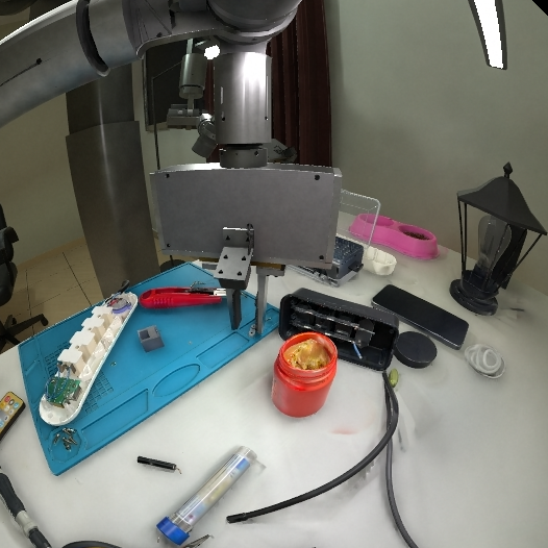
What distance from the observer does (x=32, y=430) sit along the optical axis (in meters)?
0.175

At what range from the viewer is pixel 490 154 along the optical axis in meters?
0.674

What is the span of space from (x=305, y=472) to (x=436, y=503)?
0.118m

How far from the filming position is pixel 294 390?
0.207 metres

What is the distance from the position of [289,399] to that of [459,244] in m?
0.952

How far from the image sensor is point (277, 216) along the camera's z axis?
22.6cm

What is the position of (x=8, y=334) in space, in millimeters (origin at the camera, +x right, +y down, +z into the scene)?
(-1613, 321, 1125)

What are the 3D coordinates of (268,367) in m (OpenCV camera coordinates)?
(-0.006, 0.098, 0.284)

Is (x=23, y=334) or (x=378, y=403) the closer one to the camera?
(x=378, y=403)

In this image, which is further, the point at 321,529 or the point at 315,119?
the point at 315,119

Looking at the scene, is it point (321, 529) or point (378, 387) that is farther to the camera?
point (378, 387)

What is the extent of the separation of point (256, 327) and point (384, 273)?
0.268m

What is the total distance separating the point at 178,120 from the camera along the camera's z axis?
0.855m

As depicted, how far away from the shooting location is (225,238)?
0.792 feet

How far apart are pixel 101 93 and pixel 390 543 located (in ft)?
2.748

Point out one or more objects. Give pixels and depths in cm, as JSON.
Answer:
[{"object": "red flux jar", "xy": [305, 394], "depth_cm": 20.7}, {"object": "yellow rectangular slab", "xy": [4, 416], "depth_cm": 17.2}, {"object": "black plastic housing", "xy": [364, 335], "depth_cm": 29.2}]

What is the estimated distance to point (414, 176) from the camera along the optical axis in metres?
0.901

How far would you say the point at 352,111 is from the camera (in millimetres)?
957
